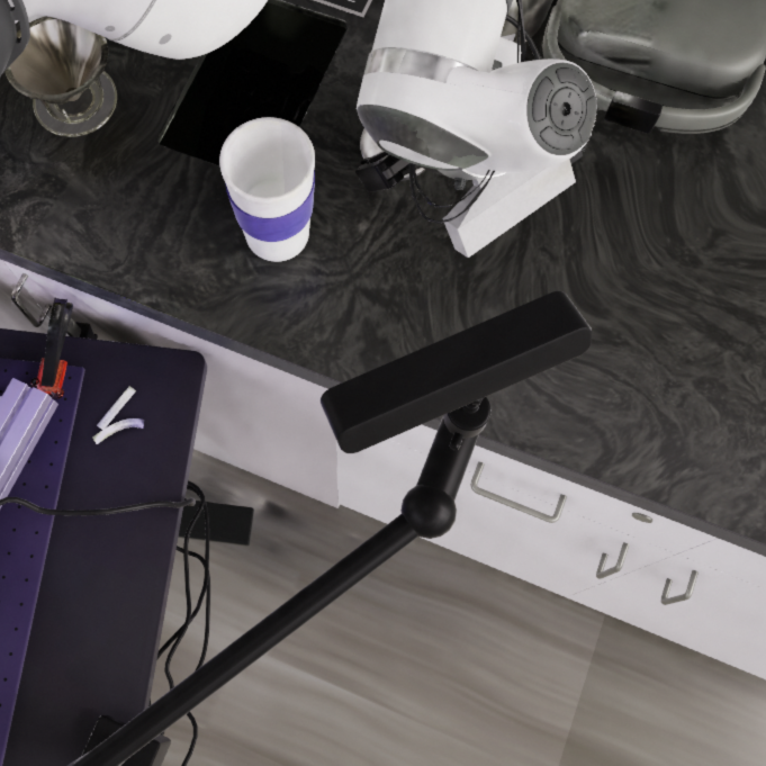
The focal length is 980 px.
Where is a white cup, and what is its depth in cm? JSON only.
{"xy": [279, 173], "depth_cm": 100.3}
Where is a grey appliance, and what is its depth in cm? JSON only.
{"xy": [650, 28], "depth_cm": 101.7}
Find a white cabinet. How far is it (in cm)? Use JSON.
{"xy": [690, 604], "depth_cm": 133.8}
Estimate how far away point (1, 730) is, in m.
1.009
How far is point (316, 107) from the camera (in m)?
1.110
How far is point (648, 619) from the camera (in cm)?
156.0
